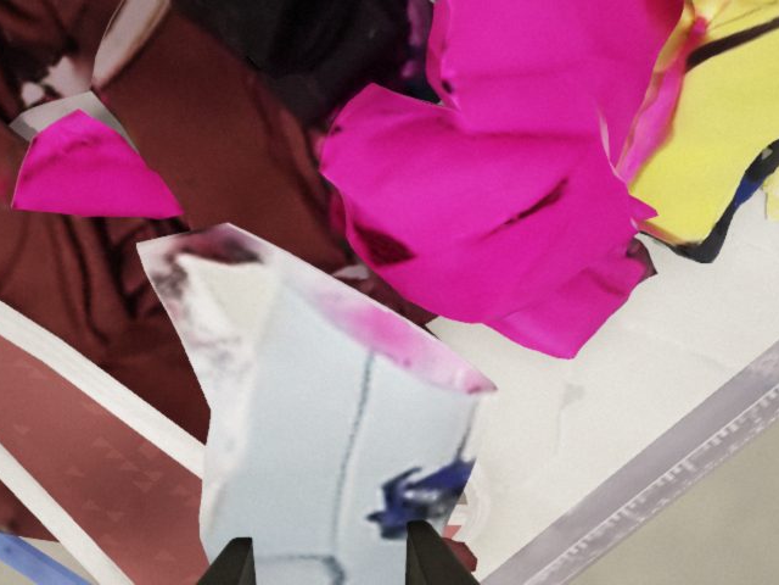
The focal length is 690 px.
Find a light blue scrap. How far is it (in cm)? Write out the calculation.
Position in the image: (309, 372)
Opposite edges: (209, 426), (476, 368)
Span in the image = √((476 - 209)² + (426 - 368)²) = 273 px
True span ≈ 3.8 cm
Depth = focal length × true span / span in the image = 690 × 3.8 / 273 = 9.6 cm
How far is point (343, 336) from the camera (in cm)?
9.2
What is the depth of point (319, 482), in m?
0.101
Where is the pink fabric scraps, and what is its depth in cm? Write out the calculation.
Position in the image: (538, 179)
Opposite edges: (322, 150), (621, 179)
Span in the image = √((621 - 322)² + (179 - 150)²) = 300 px
True span ≈ 6.8 cm
Depth = focal length × true span / span in the image = 690 × 6.8 / 300 = 15.6 cm
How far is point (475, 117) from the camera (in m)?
0.152
